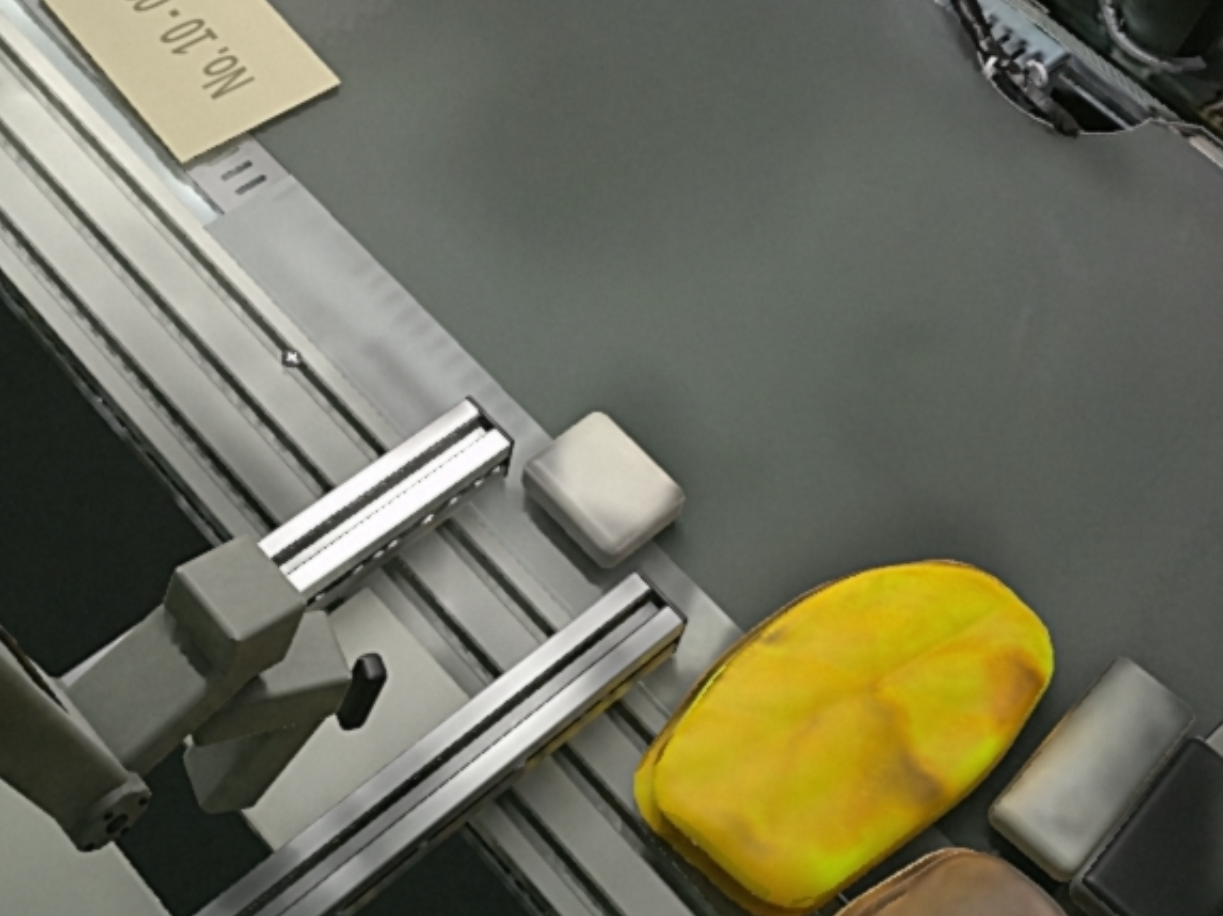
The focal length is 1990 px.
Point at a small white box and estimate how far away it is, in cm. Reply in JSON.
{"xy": [605, 475], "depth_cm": 85.2}
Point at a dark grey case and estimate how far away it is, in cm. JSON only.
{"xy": [1183, 867], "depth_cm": 77.2}
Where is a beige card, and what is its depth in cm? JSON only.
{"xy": [203, 9], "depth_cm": 101.8}
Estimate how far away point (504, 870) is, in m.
0.789
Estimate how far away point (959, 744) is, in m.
0.788
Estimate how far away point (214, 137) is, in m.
0.968
